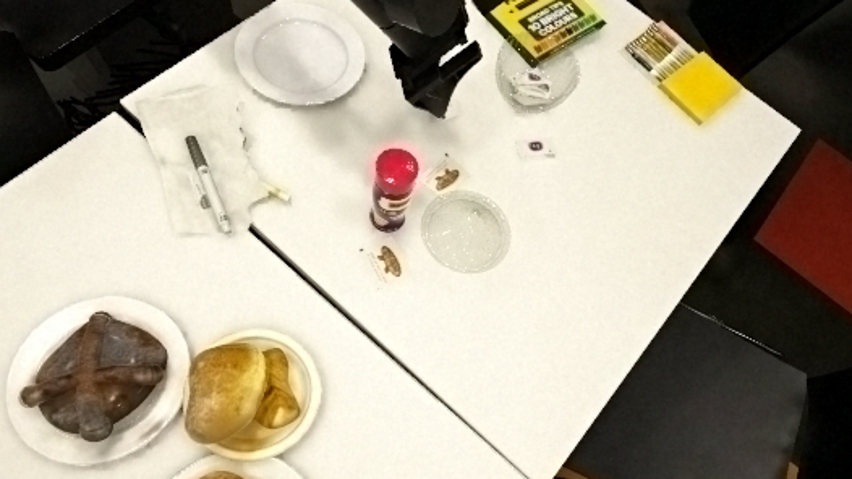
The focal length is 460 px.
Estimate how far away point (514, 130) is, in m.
0.699
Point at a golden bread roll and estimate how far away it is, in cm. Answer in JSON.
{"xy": [208, 419], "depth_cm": 45.6}
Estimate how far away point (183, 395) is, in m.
0.511
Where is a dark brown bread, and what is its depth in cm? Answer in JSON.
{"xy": [89, 373], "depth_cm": 47.9}
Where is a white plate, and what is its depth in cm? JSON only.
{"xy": [308, 44], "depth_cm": 69.8}
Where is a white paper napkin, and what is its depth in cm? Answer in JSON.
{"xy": [221, 146], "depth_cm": 60.3}
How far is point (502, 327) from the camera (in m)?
0.598
